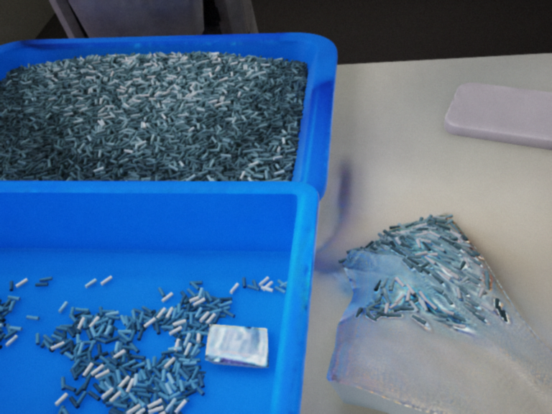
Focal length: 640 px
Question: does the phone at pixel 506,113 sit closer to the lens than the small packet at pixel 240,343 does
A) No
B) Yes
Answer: A

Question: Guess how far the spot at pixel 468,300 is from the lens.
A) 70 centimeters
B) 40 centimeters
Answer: B

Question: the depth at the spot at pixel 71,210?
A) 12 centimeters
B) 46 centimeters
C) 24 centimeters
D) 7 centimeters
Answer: B

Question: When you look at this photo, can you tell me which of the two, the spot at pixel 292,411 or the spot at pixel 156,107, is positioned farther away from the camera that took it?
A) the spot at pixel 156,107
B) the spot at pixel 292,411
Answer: A

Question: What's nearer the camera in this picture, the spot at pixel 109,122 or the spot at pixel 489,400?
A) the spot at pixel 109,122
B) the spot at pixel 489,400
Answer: B

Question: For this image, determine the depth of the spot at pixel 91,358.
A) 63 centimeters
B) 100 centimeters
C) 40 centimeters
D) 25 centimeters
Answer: C

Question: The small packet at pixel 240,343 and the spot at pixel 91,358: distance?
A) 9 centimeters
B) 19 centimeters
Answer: A

